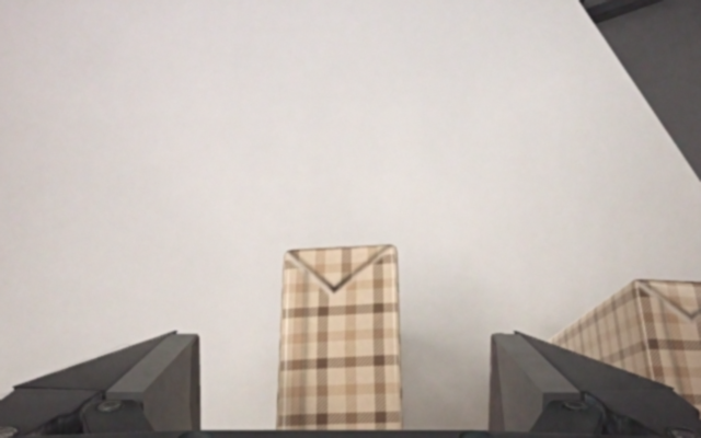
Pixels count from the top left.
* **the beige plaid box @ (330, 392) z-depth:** 15.6 centimeters
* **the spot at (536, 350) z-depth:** 12.3 centimeters
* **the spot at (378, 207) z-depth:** 28.9 centimeters
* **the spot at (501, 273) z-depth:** 27.7 centimeters
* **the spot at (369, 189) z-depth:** 29.2 centimeters
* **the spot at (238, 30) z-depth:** 32.7 centimeters
